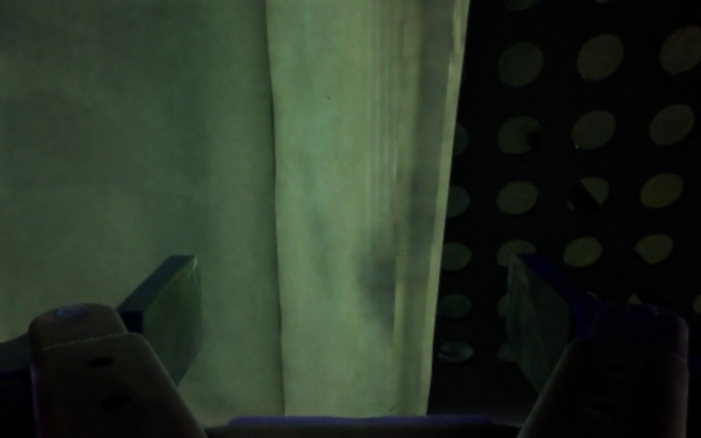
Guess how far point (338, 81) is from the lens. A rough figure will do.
Its depth is about 5 inches.

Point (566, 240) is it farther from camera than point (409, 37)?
yes

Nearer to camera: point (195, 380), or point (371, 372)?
It's point (371, 372).

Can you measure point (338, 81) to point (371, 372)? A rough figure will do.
3 inches or so.

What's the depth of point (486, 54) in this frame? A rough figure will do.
It's 7 inches away.

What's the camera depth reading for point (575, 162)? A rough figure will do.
Approximately 7 inches.

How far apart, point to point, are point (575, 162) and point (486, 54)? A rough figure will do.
Roughly 2 inches.

